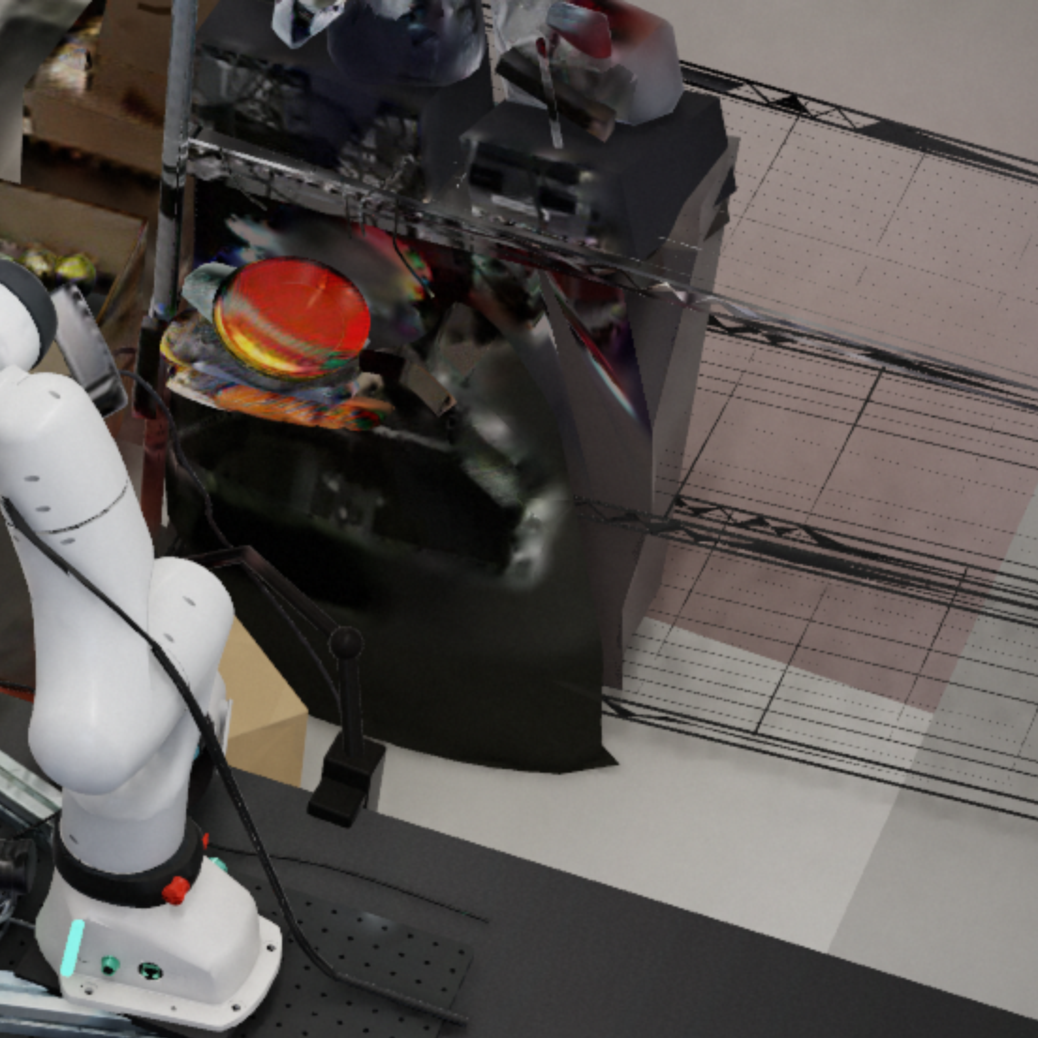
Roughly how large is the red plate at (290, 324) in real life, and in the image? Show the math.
Actual size ≈ 16.4 cm
Opposite edges: (220, 315), (368, 315)
Apparent size = 368 - 220 = 148 px
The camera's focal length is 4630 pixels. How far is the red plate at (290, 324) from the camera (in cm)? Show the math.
Depth = focal length * actual size / apparent size = 4630 * 16.4 / 148 = 513.1 cm
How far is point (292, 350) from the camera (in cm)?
506.4
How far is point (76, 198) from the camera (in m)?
5.71
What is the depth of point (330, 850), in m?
4.40
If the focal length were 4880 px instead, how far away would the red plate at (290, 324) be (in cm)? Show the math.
Depth = focal length * actual size / apparent size = 4880 * 16.4 / 148 = 540.8 cm
